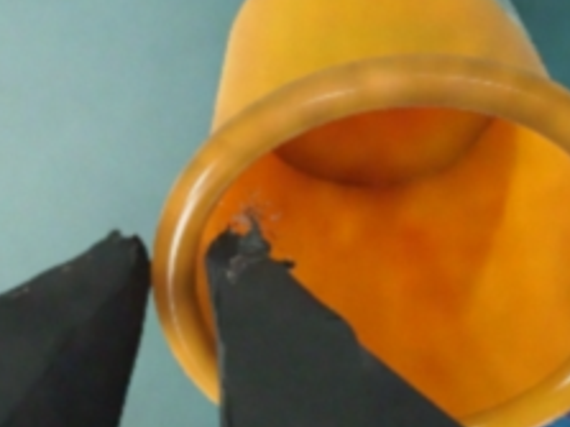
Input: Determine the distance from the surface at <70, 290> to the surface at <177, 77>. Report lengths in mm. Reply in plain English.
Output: The real-world distance between the surface at <70, 290> and the surface at <177, 77> is approximately 116 millimetres.
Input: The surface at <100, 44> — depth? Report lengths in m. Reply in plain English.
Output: In this image, the depth of the surface at <100, 44> is roughly 0.201 metres.
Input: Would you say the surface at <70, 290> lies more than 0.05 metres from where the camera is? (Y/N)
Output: Y
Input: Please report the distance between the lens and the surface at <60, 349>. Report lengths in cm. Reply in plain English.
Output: The surface at <60, 349> is at a depth of 8.1 centimetres.
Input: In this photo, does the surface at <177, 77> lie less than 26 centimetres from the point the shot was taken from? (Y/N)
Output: Y
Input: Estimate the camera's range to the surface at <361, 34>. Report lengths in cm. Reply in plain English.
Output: Measured from the camera, the surface at <361, 34> is 11.2 centimetres away.
